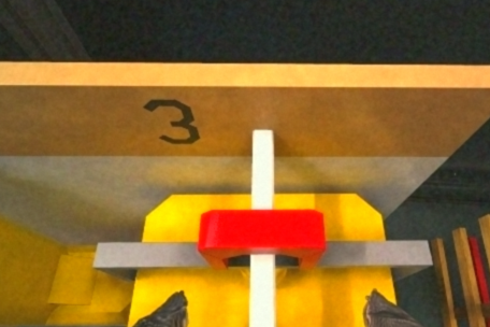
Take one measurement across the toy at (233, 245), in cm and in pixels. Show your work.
True size ~ 13.5 cm
Opposite edges: (96, 246), (428, 245)
Size in the image = sqrt((428 - 96)**2 + (246 - 245)**2) = 332 px
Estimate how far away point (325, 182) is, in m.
0.18
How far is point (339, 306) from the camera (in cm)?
15.5
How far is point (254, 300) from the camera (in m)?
0.10
